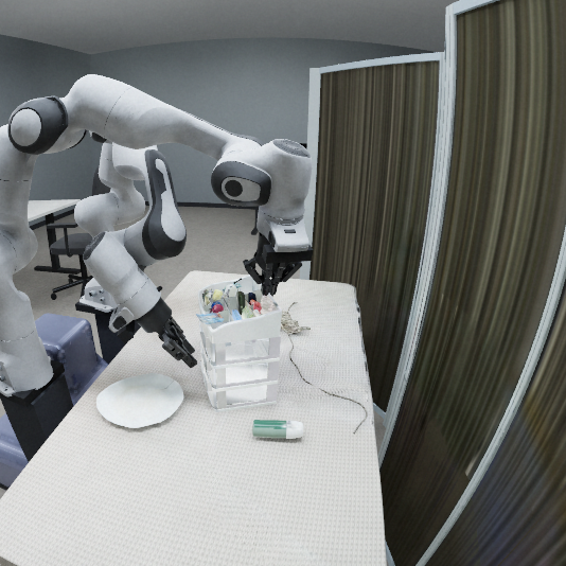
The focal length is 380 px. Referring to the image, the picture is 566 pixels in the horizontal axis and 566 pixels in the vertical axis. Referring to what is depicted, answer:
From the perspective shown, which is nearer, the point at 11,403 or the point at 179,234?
the point at 179,234

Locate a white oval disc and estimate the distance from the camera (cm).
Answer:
[139, 391], 86.1 cm

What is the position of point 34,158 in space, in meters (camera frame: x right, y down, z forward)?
(-0.498, -0.255, 0.630)

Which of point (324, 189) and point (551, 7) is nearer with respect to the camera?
point (551, 7)

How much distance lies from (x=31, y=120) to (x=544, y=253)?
91.7 centimetres

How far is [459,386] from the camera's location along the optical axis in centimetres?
82.8

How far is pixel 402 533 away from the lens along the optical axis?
1.017 meters

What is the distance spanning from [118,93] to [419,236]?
1.248 meters

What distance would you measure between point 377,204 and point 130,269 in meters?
1.239

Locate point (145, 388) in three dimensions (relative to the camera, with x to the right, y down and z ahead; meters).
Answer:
(-0.335, 0.261, 0.875)

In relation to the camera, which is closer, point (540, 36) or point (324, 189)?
point (540, 36)

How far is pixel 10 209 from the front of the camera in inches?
24.70

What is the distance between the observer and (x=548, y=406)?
0.492 meters

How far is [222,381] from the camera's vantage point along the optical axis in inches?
31.32

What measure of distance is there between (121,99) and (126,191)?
568mm

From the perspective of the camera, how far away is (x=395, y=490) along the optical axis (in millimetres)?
1102

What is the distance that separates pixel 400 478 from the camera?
1.083 meters

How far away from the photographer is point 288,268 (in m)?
0.829
